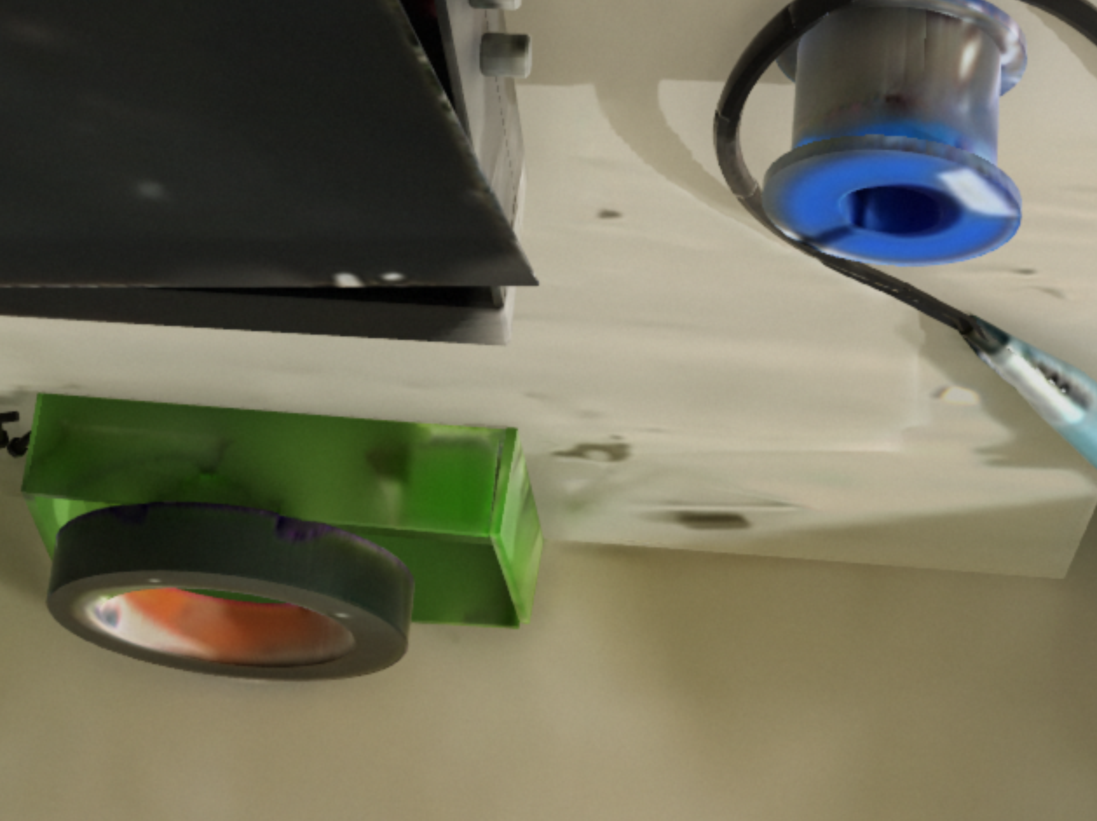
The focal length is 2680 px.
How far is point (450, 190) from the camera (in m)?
0.507
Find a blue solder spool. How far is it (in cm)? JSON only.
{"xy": [895, 75], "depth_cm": 50.9}
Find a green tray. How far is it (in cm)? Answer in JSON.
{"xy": [370, 474], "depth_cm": 75.1}
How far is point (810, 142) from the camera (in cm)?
51.3
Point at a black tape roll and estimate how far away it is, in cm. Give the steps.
Location: (138, 551)
Edge pixels: (50, 568), (411, 613)
Apparent size = sqrt((411 - 50)^2 + (613 - 568)^2) = 364 px
Physical size ≈ 10.4 cm
Depth = focal length * physical size / apparent size = 2680 * 10.4 / 364 = 76.6 cm
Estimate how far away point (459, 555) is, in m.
0.843
